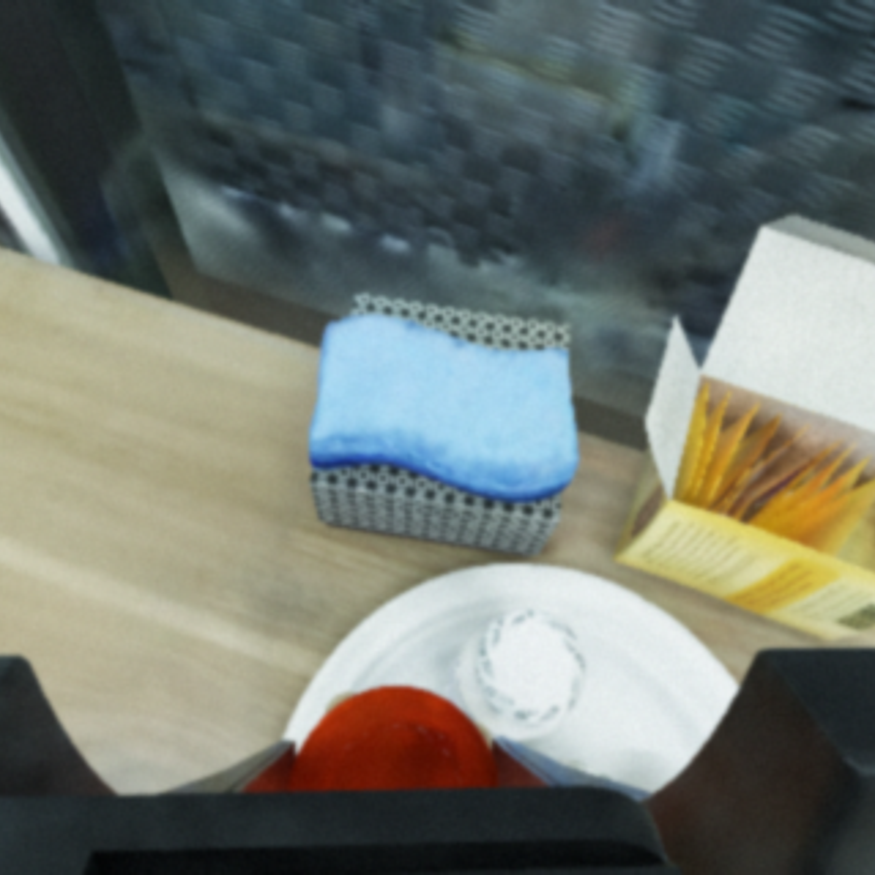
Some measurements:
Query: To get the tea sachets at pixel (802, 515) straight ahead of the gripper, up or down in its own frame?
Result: Down
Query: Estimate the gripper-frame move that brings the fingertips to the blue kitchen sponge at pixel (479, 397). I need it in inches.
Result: 1.5 inches to the right, then 0.6 inches up, then 6.5 inches forward
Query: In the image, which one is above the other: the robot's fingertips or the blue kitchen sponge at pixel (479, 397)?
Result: The blue kitchen sponge at pixel (479, 397)
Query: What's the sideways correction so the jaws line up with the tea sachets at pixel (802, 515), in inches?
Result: 7.0 inches to the right
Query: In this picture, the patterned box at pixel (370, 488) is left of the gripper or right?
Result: Left
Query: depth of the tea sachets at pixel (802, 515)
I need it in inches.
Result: 11.8 inches
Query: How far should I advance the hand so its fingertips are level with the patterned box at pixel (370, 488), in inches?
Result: 6.0 inches
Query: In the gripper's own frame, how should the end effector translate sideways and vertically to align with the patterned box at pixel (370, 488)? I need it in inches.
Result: 0.4 inches to the left, then 0.8 inches down
